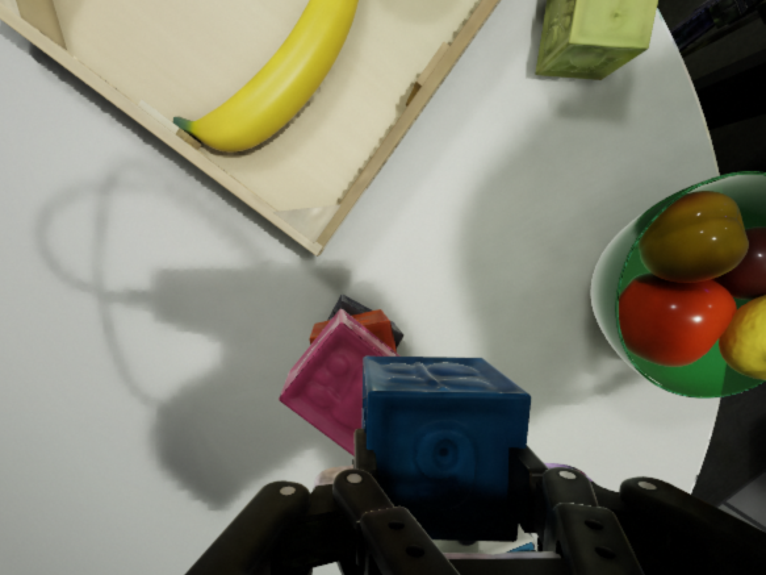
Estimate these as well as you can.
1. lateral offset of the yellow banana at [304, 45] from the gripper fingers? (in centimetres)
left: 6
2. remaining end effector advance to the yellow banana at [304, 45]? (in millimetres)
170
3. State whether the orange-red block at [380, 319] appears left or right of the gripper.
left
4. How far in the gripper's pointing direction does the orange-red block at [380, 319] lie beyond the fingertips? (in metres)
0.13
